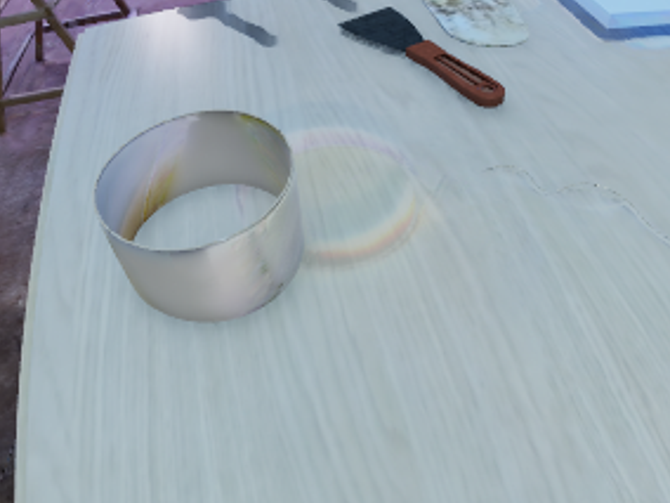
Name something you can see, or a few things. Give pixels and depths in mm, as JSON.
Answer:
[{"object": "scraper", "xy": [487, 95], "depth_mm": 447}, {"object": "flat mottled slab", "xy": [487, 20], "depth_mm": 543}]

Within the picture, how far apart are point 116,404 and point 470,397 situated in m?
0.184

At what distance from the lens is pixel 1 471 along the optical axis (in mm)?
1245

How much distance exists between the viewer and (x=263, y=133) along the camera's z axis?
36.3 cm

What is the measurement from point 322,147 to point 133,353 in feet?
0.642

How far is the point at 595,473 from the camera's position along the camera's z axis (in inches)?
10.54

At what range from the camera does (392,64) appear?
0.500 m

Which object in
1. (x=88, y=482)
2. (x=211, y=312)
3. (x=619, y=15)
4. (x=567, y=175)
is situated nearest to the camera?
(x=88, y=482)

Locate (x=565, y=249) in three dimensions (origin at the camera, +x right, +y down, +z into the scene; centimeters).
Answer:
(14.1, -0.1, 36.1)

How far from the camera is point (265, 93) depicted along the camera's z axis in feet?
1.579

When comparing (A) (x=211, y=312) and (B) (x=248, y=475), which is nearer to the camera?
(B) (x=248, y=475)

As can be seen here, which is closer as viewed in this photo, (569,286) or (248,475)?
(248,475)

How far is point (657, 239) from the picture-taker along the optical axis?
14.22 inches

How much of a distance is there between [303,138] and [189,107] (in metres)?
0.104

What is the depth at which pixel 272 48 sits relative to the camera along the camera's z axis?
52.8 centimetres

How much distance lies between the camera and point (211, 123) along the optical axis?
37.2 centimetres

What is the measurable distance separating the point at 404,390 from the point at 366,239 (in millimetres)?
104

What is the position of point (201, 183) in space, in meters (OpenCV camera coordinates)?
(-0.090, -0.046, 0.407)
